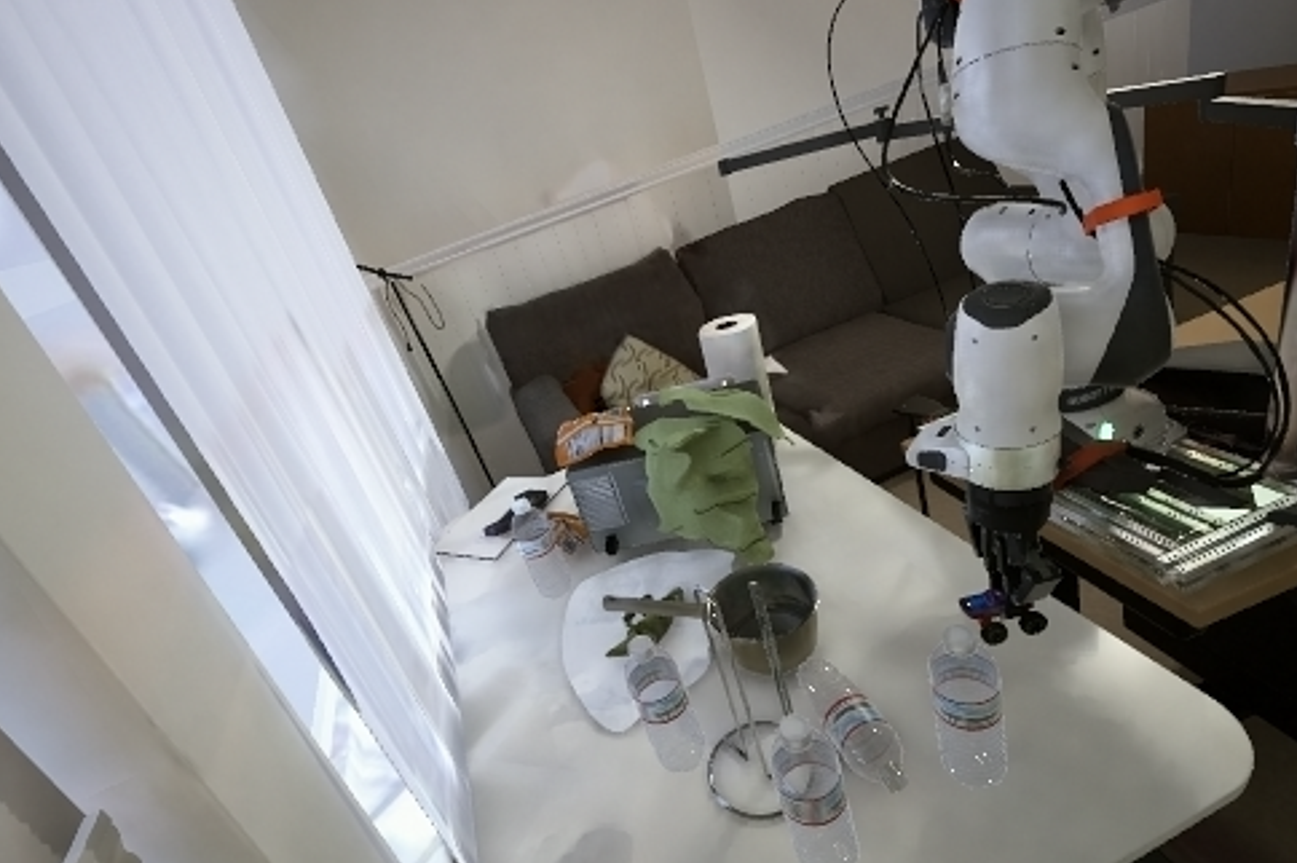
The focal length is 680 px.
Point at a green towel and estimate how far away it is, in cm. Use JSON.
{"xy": [708, 489], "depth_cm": 108.2}
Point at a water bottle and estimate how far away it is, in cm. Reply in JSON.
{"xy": [872, 733], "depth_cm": 73.3}
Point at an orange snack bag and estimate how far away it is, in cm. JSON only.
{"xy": [593, 432], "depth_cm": 121.6}
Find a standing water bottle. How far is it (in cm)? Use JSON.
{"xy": [974, 708], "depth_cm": 65.0}
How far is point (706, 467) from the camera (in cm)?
108.7
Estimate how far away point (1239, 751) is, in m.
0.668
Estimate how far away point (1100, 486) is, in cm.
62.5
